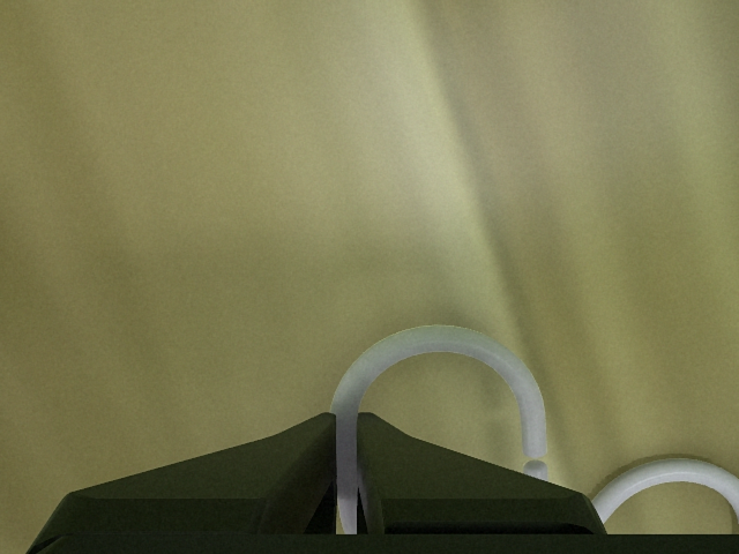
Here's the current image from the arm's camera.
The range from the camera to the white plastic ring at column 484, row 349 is 5.2 in.
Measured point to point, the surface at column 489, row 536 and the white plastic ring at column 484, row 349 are 2.8 in apart.
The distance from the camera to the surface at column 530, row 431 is 5.4 in.
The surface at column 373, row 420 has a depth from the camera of 5.0 in.
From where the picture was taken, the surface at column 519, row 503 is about 2.6 in away.
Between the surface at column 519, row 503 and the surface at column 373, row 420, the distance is 2.4 in.
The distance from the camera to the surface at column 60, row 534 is 2.5 in.
